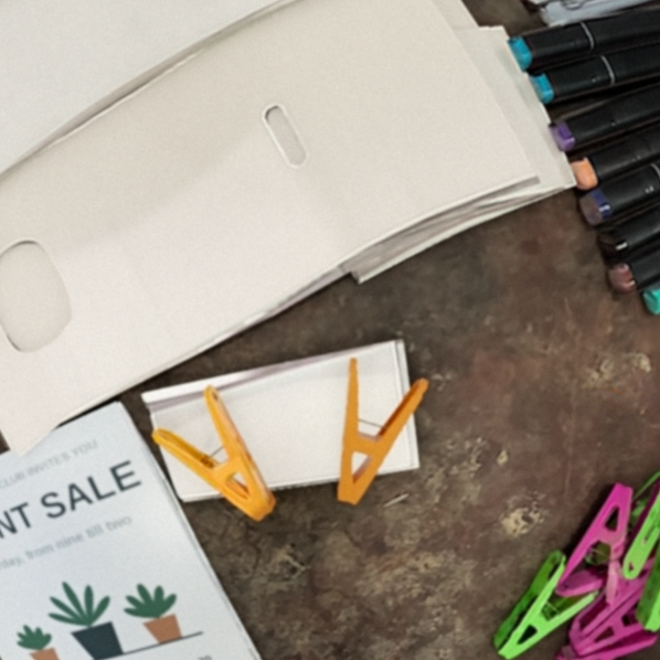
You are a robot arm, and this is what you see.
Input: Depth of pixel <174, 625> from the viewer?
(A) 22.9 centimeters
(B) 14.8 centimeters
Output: A
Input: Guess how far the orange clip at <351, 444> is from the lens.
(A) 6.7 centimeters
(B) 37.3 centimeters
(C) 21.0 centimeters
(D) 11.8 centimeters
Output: C
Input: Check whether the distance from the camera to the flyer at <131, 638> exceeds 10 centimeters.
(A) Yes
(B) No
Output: A
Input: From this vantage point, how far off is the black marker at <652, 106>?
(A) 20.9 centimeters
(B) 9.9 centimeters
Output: A
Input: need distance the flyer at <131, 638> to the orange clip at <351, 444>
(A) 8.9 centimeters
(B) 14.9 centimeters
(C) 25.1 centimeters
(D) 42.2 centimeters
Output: B
